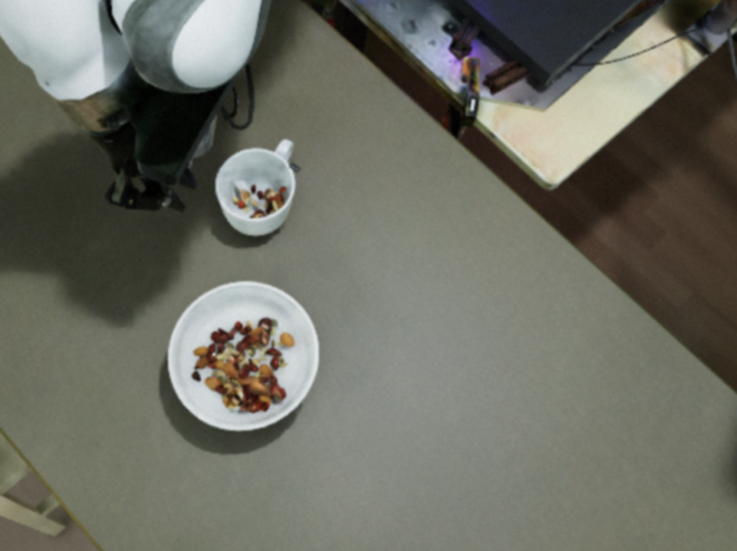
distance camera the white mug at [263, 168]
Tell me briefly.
1017 mm.
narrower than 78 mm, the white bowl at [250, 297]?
No
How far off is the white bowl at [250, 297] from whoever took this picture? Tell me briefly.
Approximately 963 mm.
